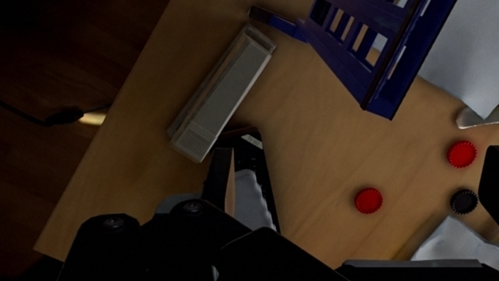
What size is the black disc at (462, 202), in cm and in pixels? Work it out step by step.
Actual span ≈ 3.2 cm
Endpoints: (454, 211), (473, 192)
Apparent span = √((473 - 454)² + (211 - 192)²) = 27 px
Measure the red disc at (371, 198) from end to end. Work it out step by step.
Actual span ≈ 3.2 cm
Endpoints: (356, 207), (381, 194)
Apparent span = √((381 - 356)² + (207 - 194)²) = 28 px
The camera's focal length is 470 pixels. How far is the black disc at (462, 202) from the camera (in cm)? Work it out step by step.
Depth = focal length · actual span / apparent span = 470 · 3.2 / 27 = 55.7 cm
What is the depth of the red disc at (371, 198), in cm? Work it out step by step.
Depth = focal length · actual span / apparent span = 470 · 3.2 / 28 = 53.7 cm
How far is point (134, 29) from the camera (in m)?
1.161
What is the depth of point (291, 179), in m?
0.525
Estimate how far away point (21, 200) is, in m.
1.324
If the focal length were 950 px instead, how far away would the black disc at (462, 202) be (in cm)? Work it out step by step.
Depth = focal length · actual span / apparent span = 950 · 3.2 / 27 = 112.6 cm
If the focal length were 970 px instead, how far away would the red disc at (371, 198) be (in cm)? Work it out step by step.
Depth = focal length · actual span / apparent span = 970 · 3.2 / 28 = 110.9 cm
